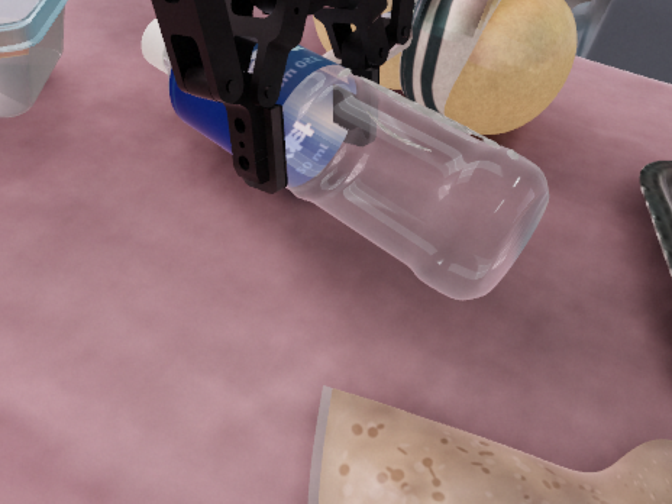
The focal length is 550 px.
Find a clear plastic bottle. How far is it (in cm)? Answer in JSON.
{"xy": [481, 194], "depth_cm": 18.3}
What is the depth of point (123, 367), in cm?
18.1
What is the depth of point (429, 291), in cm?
22.9
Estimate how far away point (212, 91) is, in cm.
19.1
